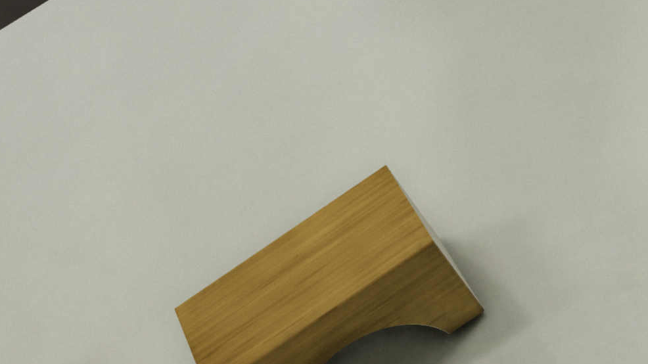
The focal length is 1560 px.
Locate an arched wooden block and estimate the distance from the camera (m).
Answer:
(412, 279), 0.333 m

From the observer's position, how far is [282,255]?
34.8cm

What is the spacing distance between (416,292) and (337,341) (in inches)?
0.79

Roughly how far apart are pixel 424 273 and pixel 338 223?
0.03m

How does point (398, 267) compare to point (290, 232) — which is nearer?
point (398, 267)

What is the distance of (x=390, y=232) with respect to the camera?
33.6 centimetres

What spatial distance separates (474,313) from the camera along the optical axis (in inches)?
13.61

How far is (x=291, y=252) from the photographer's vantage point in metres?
0.35

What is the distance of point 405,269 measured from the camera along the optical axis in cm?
33.1

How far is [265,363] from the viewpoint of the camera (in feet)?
1.09

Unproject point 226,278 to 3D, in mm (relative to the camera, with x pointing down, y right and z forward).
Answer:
(22, -22, 352)

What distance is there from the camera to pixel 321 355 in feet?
1.11

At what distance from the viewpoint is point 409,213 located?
337 millimetres

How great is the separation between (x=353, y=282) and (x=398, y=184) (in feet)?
0.09

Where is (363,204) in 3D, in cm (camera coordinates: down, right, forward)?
(0.5, 0.9, 34.5)
